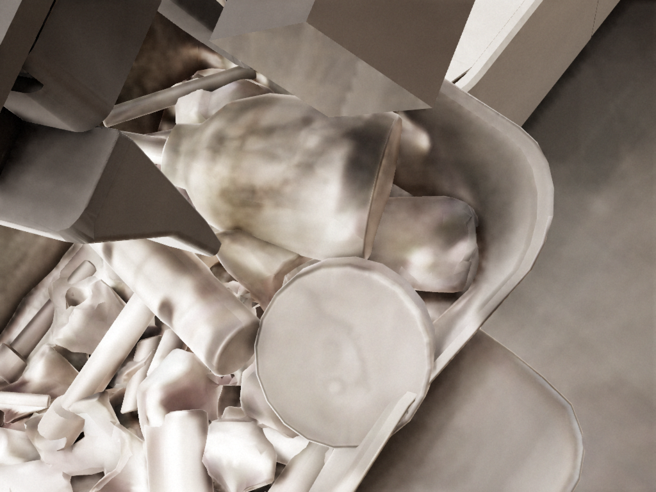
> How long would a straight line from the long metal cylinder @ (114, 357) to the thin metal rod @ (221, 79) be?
Just about 73 mm.
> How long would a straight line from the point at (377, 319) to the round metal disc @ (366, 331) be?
Just about 4 mm.
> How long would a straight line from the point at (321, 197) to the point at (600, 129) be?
Just about 611 mm.
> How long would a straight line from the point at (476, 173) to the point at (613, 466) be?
Just about 544 mm.
